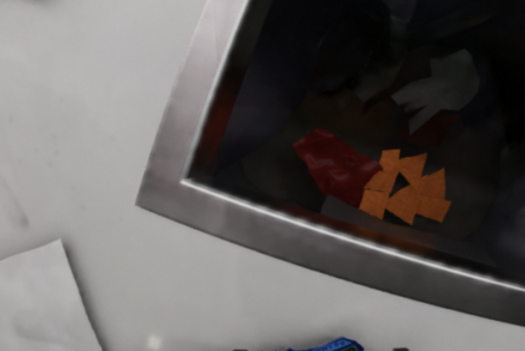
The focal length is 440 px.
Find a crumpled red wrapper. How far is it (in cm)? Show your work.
Position in the image: (341, 167)
Edge pixels: (318, 187), (346, 143)
Size in pixels = √((346 − 318)² + (187 − 143)²) = 52 px
Physical size ≈ 6.1 cm
Distance from the camera = focal length × physical size / size in pixels = 440 × 6.1 / 52 = 51.6 cm
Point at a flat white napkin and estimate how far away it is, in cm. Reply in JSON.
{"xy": [24, 343], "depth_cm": 16.7}
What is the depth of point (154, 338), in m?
0.174
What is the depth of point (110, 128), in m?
0.178
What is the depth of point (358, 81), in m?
0.565
